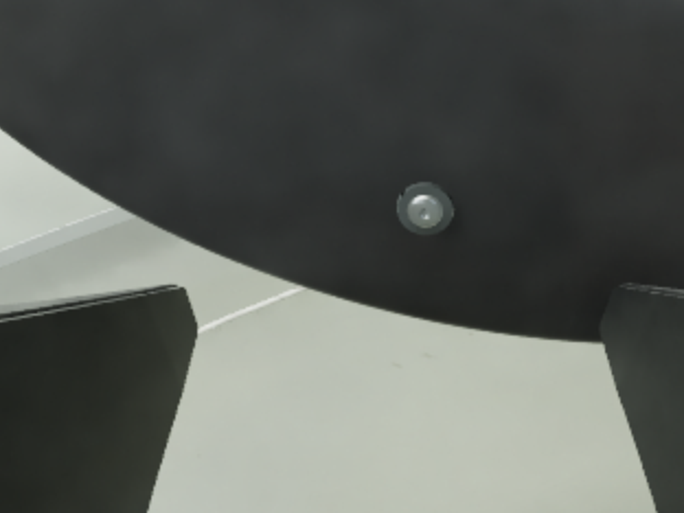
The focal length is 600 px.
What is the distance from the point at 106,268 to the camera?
778 millimetres

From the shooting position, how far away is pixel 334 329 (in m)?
0.56

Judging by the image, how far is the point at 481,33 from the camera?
0.09m

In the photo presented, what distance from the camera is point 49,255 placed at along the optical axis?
2.822 feet

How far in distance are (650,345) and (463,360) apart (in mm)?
420

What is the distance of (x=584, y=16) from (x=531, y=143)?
2.3 cm

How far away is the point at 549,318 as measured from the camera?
0.380 feet

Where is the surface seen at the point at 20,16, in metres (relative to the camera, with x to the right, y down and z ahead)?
(-0.062, -0.045, 0.099)

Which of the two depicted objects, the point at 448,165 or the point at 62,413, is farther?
the point at 448,165

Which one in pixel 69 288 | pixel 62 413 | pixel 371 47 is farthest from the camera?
pixel 69 288

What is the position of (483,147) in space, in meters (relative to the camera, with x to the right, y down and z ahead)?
(0.024, -0.018, 0.099)

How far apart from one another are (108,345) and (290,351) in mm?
483

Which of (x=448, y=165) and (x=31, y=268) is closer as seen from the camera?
(x=448, y=165)

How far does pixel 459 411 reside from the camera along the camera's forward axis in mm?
443

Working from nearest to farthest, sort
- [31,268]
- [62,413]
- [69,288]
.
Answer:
[62,413] → [69,288] → [31,268]

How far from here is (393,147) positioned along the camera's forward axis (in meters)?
0.10

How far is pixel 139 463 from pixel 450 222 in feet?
0.22

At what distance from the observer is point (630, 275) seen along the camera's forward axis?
0.11 metres

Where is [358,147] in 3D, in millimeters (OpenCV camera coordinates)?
(3, -19, 103)

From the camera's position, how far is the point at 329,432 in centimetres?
45.1

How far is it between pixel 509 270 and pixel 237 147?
0.06 metres

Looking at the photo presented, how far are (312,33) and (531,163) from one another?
4.3 centimetres
